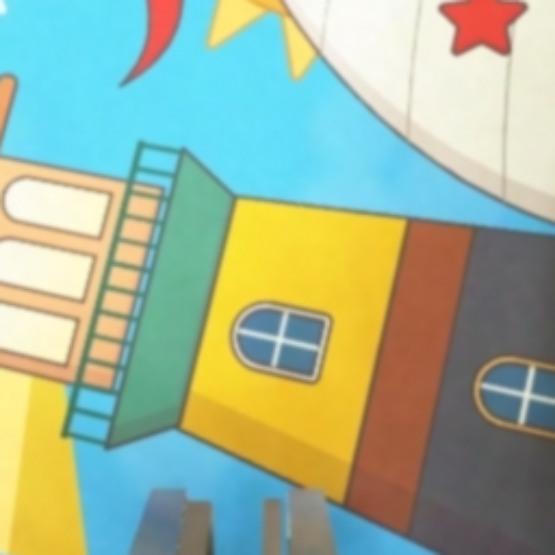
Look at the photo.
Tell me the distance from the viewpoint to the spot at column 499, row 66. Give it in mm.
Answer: About 201 mm.
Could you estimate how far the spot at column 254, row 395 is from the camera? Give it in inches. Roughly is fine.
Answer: It's about 8 in away.
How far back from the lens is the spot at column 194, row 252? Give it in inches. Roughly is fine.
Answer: It's 8 in away.
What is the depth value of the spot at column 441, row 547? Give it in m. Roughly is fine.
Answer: The depth is 0.19 m.
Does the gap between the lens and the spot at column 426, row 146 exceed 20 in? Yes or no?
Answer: no
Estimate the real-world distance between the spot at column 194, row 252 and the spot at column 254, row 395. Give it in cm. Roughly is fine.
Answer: That's roughly 4 cm.
